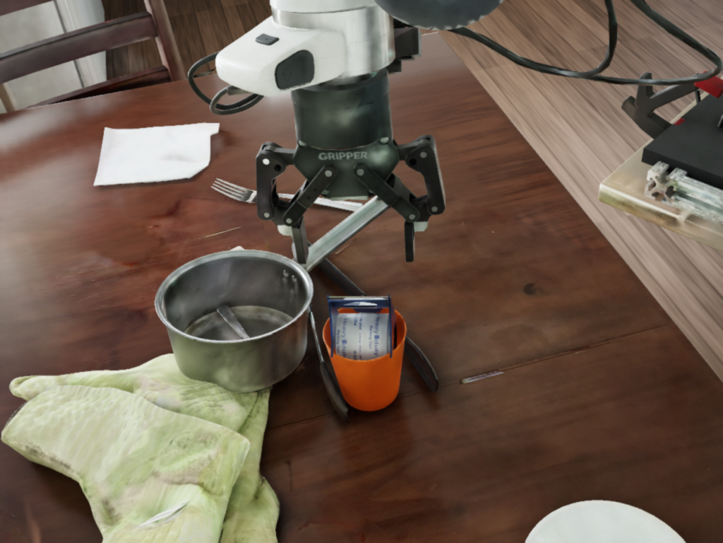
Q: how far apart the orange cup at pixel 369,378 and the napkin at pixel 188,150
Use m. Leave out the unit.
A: 0.559
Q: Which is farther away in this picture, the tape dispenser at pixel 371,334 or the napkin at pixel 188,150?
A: napkin
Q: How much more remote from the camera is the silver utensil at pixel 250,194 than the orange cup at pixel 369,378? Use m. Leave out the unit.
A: 0.329
